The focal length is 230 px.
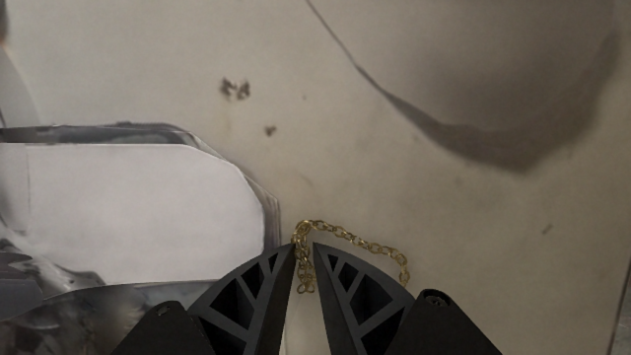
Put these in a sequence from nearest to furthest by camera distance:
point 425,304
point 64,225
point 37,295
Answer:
point 425,304, point 37,295, point 64,225

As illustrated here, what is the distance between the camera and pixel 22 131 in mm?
103

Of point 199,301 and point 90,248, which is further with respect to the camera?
point 90,248

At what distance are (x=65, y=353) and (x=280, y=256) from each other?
5.71 inches

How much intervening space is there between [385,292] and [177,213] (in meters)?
0.095

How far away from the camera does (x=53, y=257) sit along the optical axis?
110mm

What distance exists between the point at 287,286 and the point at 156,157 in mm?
81

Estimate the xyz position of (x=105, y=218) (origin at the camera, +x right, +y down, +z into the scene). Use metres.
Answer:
(-0.099, 0.019, 0.106)

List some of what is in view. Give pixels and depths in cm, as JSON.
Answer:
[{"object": "gold chain", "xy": [309, 284], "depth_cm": 11.4}]

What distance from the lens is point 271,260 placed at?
9.5cm

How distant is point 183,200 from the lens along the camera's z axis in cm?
10.4

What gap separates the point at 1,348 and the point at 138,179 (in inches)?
5.31

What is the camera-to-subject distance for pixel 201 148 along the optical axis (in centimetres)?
10.5

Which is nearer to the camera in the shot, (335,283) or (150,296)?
(335,283)

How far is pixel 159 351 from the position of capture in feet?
0.138

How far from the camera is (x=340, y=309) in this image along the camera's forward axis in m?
0.061

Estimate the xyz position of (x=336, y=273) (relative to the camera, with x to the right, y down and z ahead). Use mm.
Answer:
(7, 33, 77)

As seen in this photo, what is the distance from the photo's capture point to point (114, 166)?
102 millimetres
